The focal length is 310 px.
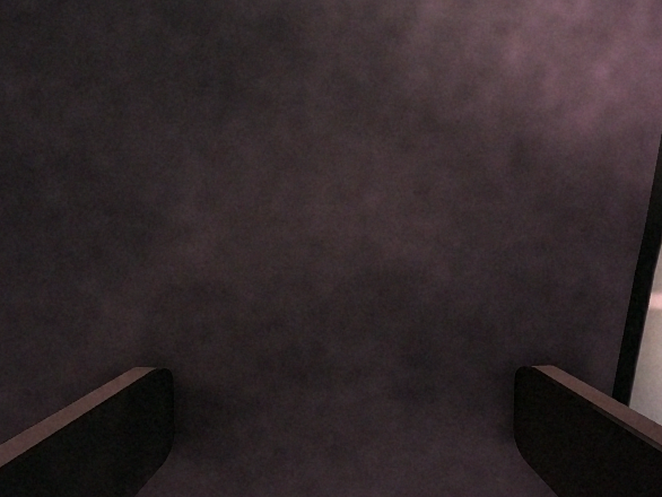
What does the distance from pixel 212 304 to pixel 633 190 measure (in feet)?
0.340

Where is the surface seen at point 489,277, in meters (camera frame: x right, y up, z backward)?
(0.038, -0.007, -0.075)

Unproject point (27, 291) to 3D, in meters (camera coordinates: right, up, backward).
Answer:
(-0.072, -0.010, -0.077)

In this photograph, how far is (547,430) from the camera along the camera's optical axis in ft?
0.213

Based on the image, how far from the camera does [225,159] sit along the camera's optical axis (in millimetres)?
74

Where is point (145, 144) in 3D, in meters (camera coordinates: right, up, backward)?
(-0.043, 0.024, -0.074)

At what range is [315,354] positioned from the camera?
0.077 meters

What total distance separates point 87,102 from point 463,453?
12.3 cm

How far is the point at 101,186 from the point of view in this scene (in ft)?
0.246

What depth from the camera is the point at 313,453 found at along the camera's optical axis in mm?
78

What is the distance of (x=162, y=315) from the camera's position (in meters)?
0.076

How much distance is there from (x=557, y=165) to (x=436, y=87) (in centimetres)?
3.4

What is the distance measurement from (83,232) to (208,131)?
0.038m

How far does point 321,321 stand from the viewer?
7.6 cm

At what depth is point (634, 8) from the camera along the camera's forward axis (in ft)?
0.232

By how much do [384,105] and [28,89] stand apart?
82 millimetres

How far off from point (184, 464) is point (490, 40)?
0.411 feet

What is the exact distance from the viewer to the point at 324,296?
0.248ft
